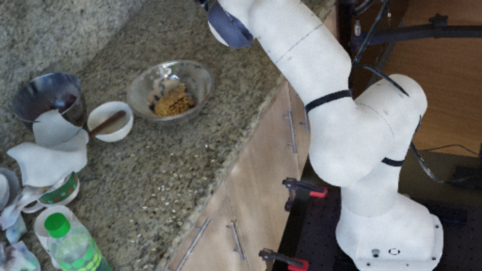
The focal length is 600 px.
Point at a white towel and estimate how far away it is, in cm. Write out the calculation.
Location: (49, 151)
Endpoints: (18, 164), (84, 129)
Size in the image = √((84 − 18)² + (164 − 129)²) = 75 px
Actual size ≈ 19.1 cm
Depth = focal length × actual size ÷ size in the image = 600 × 19.1 ÷ 75 = 152.8 cm
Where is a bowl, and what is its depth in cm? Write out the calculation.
Location: (167, 73)
Endpoints: (127, 92), (212, 92)
Size in the image = 212 − 127 = 85 px
Actual size ≈ 24.1 cm
Depth = focal length × actual size ÷ size in the image = 600 × 24.1 ÷ 85 = 170.1 cm
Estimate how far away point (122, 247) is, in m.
1.383
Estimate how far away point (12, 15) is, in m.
1.561
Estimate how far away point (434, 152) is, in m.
1.486
